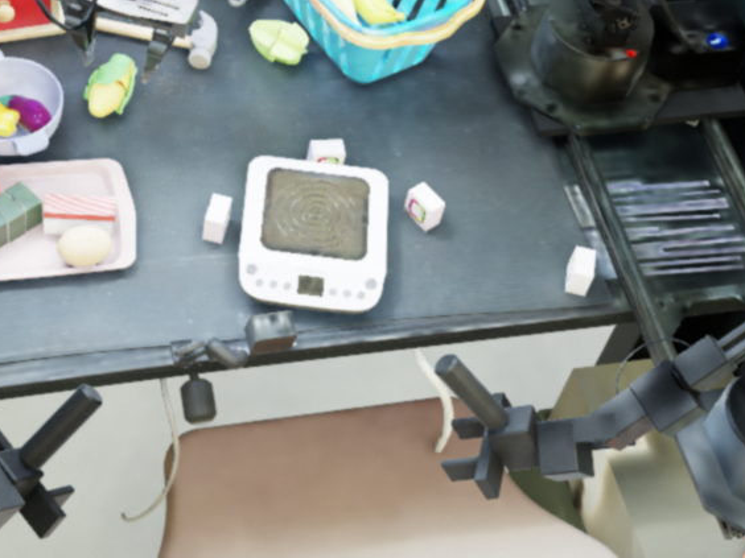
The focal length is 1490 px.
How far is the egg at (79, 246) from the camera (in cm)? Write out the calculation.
True span ≈ 5.7 cm
Edge pixels: (57, 246), (112, 246)
Span in pixels = 112 - 57 = 55 px
Distance from the camera = focal length * true span / span in pixels = 1490 * 5.7 / 55 = 154.4 cm
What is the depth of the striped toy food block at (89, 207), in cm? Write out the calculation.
True span ≈ 7.6 cm
Edge pixels: (43, 205), (116, 209)
Span in pixels = sqrt((116 - 43)^2 + (209 - 205)^2) = 73 px
Distance from the camera = focal length * true span / span in pixels = 1490 * 7.6 / 73 = 155.1 cm
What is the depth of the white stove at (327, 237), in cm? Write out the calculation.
True span ≈ 15.5 cm
Edge pixels: (241, 227), (386, 244)
Span in pixels = sqrt((386 - 241)^2 + (244 - 227)^2) = 146 px
Distance from the camera = focal length * true span / span in pixels = 1490 * 15.5 / 146 = 158.2 cm
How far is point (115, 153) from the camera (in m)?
1.671
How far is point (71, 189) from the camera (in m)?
1.631
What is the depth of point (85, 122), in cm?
169.6
